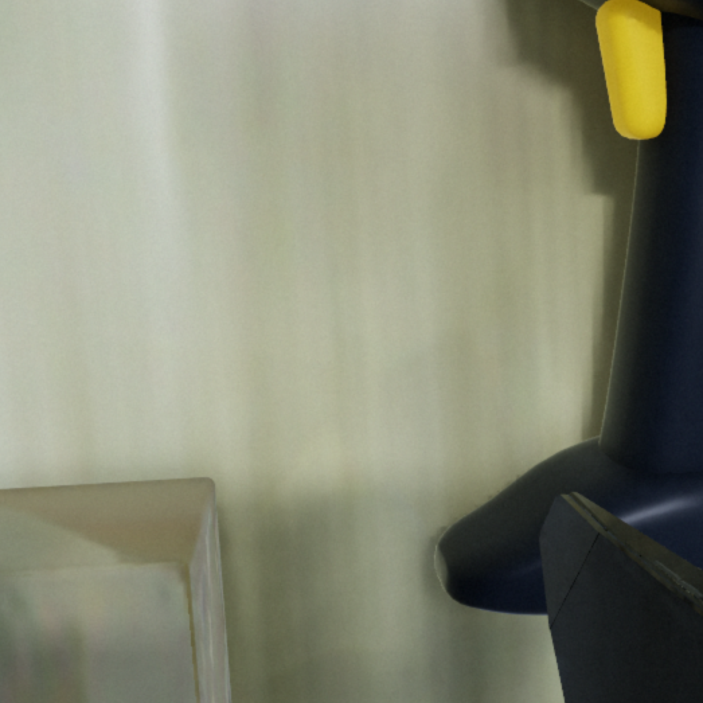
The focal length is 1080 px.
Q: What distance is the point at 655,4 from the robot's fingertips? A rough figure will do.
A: 12 cm.
